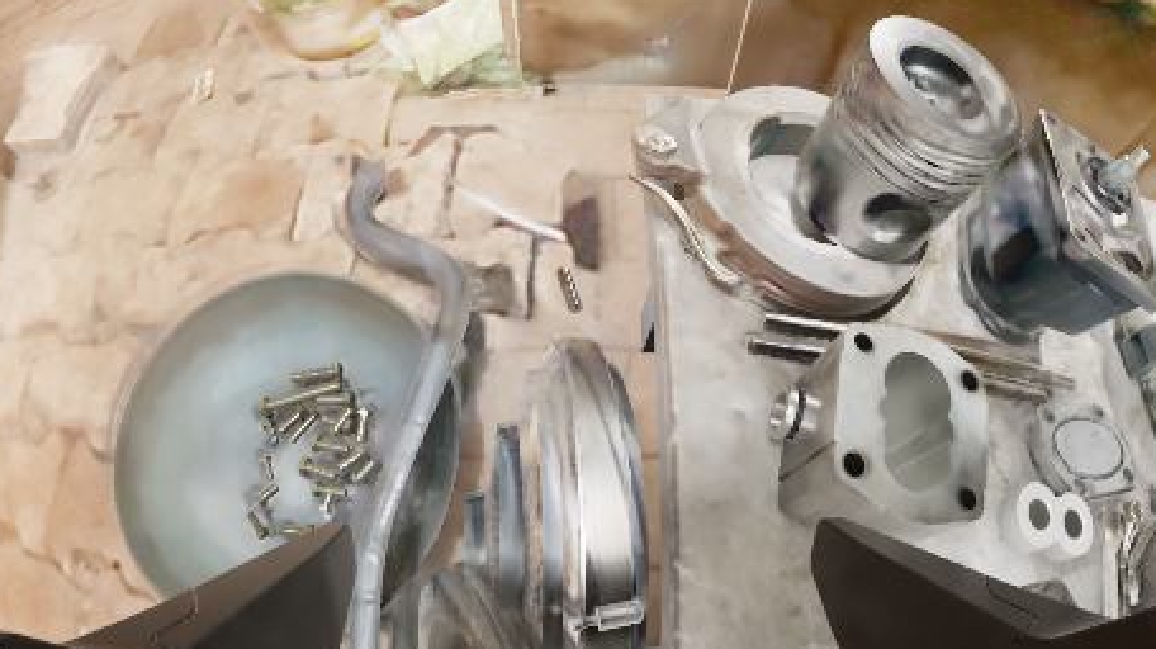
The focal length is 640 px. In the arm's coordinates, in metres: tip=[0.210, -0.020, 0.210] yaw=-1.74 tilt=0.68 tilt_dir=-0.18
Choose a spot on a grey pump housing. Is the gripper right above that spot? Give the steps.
Grey pump housing: at (924, 488)
Going straight down, the gripper lands at: (549, 620)
Gap right in the picture ≈ 0.189 m
Gap up in the picture ≈ 0.052 m
Picture right, in the arm's axes = (cos(yaw), sin(yaw)) = (cos(-1.74), sin(-1.74)) = (-0.168, -0.986)
Picture up, in the arm's axes = (-sin(yaw), cos(yaw)) = (0.986, -0.168)
Move = gap right × picture right + gap up × picture up = 0.189 × (-0.168, -0.986) + 0.052 × (0.986, -0.168) = (0.020, -0.195) m
Target = tip + move = (0.210, -0.020) + (0.020, -0.195) = (0.230, -0.215) m
Length of the move = √(0.020² + (-0.195)²) = 0.196 m
Lined up (within 0.02 m)? 0.196 ≥ 0.02, so no
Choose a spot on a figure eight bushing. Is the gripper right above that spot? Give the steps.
Figure eight bushing: at (1048, 526)
Going straight down, the gripper lands at: (549, 620)
Gap right in the picture ≈ 0.307 m
Gap up in the picture ≈ 0.029 m
Picture right, in the arm's axes = (cos(yaw), sin(yaw)) = (cos(-1.74), sin(-1.74)) = (-0.168, -0.986)
Picture up, in the arm's axes = (-sin(yaw), cos(yaw)) = (0.986, -0.168)
Move = gap right × picture right + gap up × picture up = 0.307 × (-0.168, -0.986) + 0.029 × (0.986, -0.168) = (-0.023, -0.308) m
Target = tip + move = (0.210, -0.020) + (-0.023, -0.308) = (0.187, -0.328) m
Length of the move = √((-0.023)² + (-0.308)²) = 0.309 m
Lined up (within 0.02 m)? 0.309 ≥ 0.02, so no
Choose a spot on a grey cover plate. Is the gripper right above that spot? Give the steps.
Grey cover plate: at (1098, 465)
Going straight down, the gripper lands at: (549, 620)
Gap right in the picture ≈ 0.378 m
Gap up in the picture ≈ 0.068 m
Picture right, in the arm's axes = (cos(yaw), sin(yaw)) = (cos(-1.74), sin(-1.74)) = (-0.168, -0.986)
Picture up, in the arm's axes = (-sin(yaw), cos(yaw)) = (0.986, -0.168)
Move = gap right × picture right + gap up × picture up = 0.378 × (-0.168, -0.986) + 0.068 × (0.986, -0.168) = (0.004, -0.384) m
Target = tip + move = (0.210, -0.020) + (0.004, -0.384) = (0.214, -0.404) m
Length of the move = √(0.004² + (-0.384)²) = 0.384 m
Lined up (within 0.02 m)? 0.384 ≥ 0.02, so no
